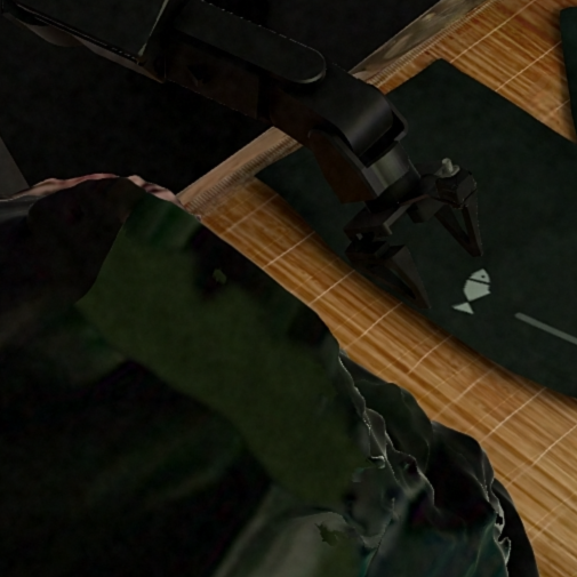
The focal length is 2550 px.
[request] By how much does the camera's distance to the point at (426, 341) exceed its distance to the point at (363, 433)? (Unit: cm) Answer in JSON.
[reply] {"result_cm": 56}
[request] Guess how far the point at (235, 435) is from the lens. (Unit: cm) Answer in JSON.
[reply] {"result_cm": 191}
[request] Is the camera closer to the point at (503, 33) than to the point at (321, 151)? Answer in JSON.
[reply] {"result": false}
[request] Distance from the point at (321, 151) to the point at (379, 551)? (Unit: cm) Answer in JSON.
[reply] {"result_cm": 55}
[request] Tell me the distance from the camera to the point at (85, 389). (Unit: cm) Answer in JSON.
[reply] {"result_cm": 195}
[request] depth of the point at (379, 551)
(Unit: cm) Answer in JSON.
[reply] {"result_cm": 185}
